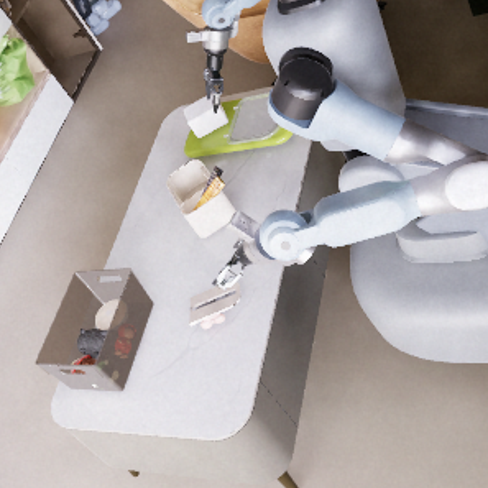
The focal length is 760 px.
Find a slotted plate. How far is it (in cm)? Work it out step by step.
Position in the image: (211, 317)
Edges: (189, 317), (241, 294)
Size in pixels = √((241 − 189)² + (317 − 294)²) = 57 px
Real size ≈ 14.3 cm
Distance = focal length × real size / size in pixels = 760 × 14.3 / 57 = 190.7 cm
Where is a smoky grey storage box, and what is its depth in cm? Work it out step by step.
Position in the image: (125, 340)
Edges: (74, 389), (122, 267)
Size in pixels = √((122 − 74)² + (389 − 267)²) = 131 px
Real size ≈ 33.0 cm
Distance = focal length × real size / size in pixels = 760 × 33.0 / 131 = 191.5 cm
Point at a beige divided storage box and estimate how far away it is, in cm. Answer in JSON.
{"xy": [186, 176], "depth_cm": 225.1}
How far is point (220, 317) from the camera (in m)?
1.85
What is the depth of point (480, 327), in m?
1.68
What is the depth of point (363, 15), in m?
1.45
